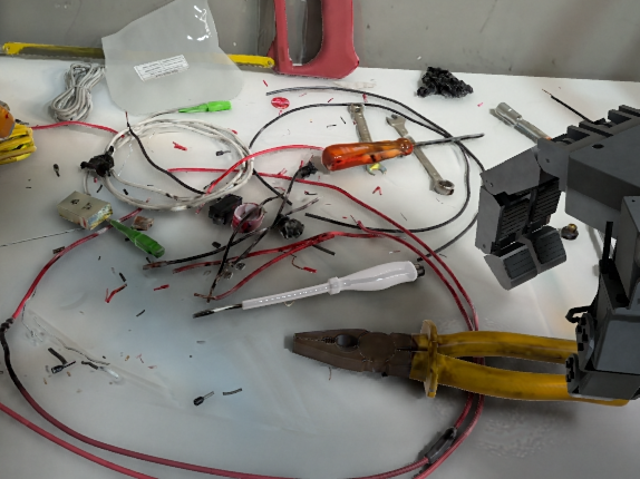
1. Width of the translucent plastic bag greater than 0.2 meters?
No.
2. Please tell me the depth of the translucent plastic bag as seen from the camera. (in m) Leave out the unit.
0.659
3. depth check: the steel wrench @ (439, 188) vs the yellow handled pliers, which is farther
steel wrench
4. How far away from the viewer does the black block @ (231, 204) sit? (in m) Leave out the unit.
0.516
